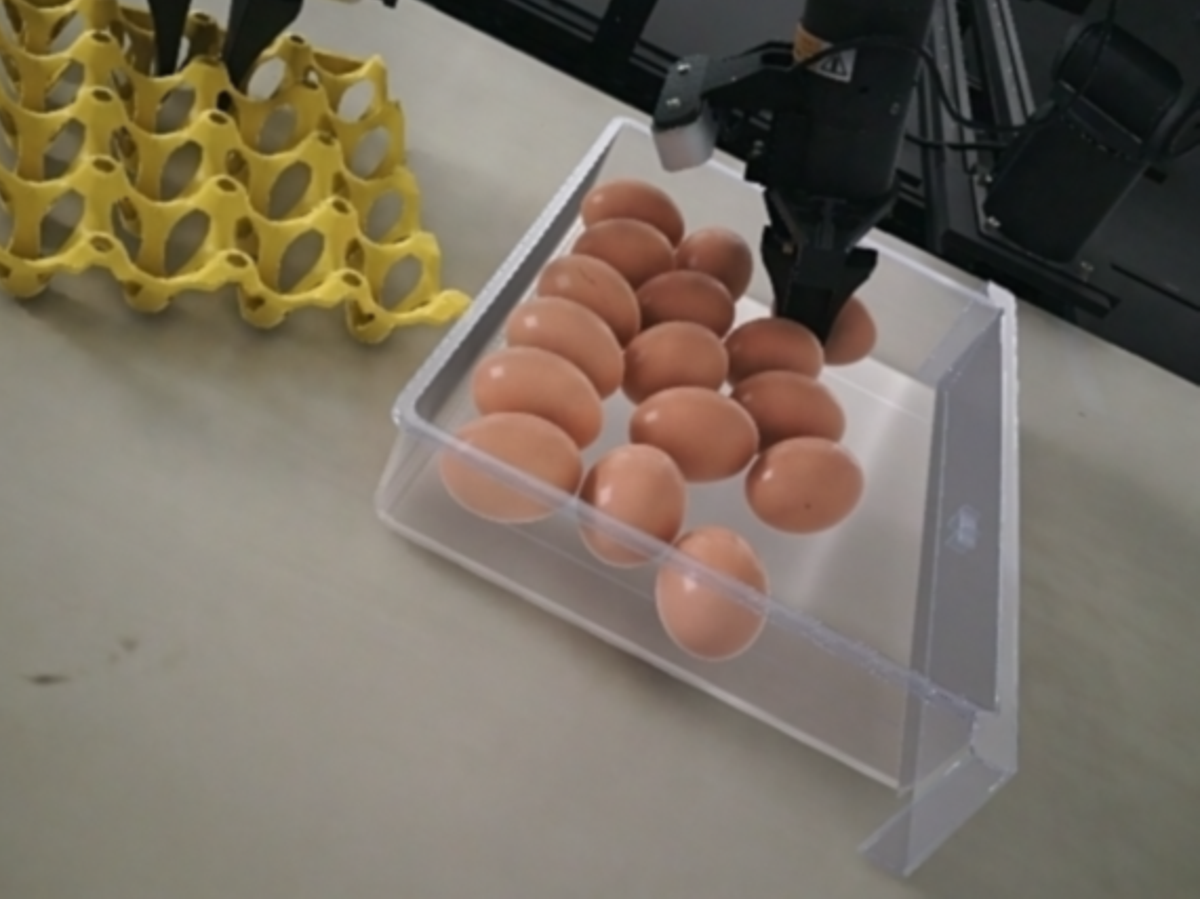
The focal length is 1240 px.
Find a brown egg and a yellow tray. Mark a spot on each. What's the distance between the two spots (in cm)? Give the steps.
Brown egg: pixel (803, 470), depth ≈ 52.0 cm
Yellow tray: pixel (228, 182), depth ≈ 51.2 cm
Offset across the image ≈ 26.7 cm
Depth offset = 52.0 − 51.2 = 0.8 cm
Total distance = √(offset across the image² + depth offset²) = √(26.7² + 0.8²) = 26.7 cm
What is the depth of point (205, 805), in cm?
36.5
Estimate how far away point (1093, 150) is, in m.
0.787
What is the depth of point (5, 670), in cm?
37.2
